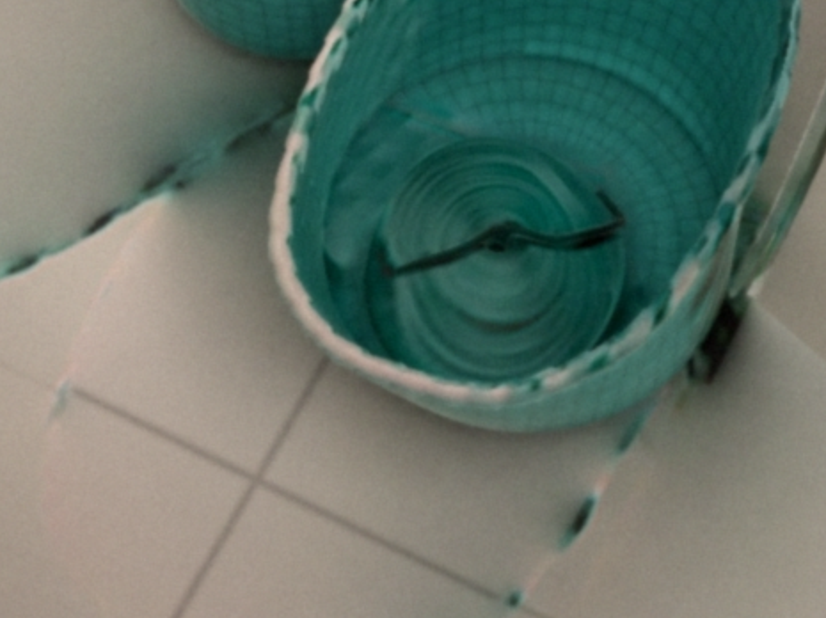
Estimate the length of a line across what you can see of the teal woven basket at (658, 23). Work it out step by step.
Physical size ≈ 26.5 cm
Edges: (317, 58), (748, 195)
Apparent size = √((748 - 317)² + (195 - 58)²) = 452 px
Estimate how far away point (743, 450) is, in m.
1.455
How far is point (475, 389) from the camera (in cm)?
129.5
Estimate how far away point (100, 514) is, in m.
1.395
